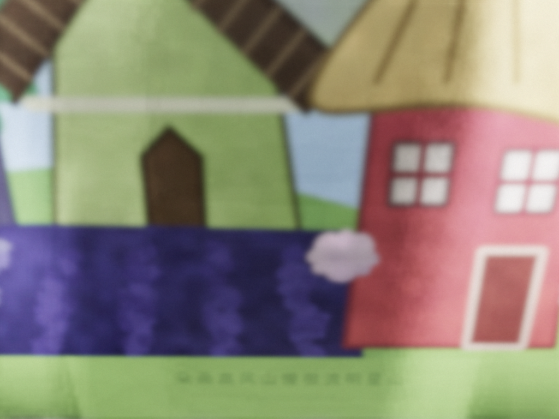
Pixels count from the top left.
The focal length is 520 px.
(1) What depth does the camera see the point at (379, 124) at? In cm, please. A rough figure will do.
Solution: Estimated at 7 cm.
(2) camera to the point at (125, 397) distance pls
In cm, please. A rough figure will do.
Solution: I'd estimate 8 cm.
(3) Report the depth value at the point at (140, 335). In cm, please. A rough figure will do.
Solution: Estimated at 8 cm.
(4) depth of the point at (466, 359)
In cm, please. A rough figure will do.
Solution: 8 cm.
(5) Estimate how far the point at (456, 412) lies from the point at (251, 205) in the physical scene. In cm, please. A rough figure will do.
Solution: Approximately 5 cm.
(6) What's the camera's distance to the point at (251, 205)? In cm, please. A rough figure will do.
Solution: Maybe 7 cm.
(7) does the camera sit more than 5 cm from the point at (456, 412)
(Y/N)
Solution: Y
